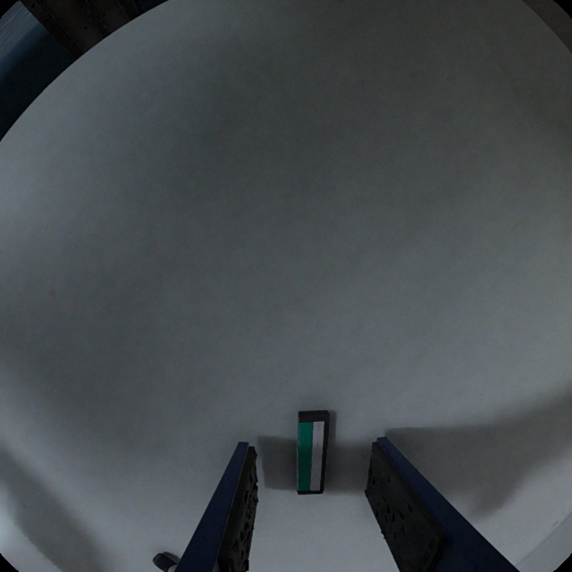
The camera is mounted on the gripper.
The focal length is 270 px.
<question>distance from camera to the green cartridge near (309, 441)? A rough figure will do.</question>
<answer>The estimated depth of the green cartridge near (309, 441) from the camera is 3 inches.</answer>
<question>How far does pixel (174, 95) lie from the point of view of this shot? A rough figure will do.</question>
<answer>Looking through the camera, pixel (174, 95) is about 3 inches away.</answer>
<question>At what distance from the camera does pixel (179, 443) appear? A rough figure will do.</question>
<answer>The distance between the lens and pixel (179, 443) is 3 inches.</answer>
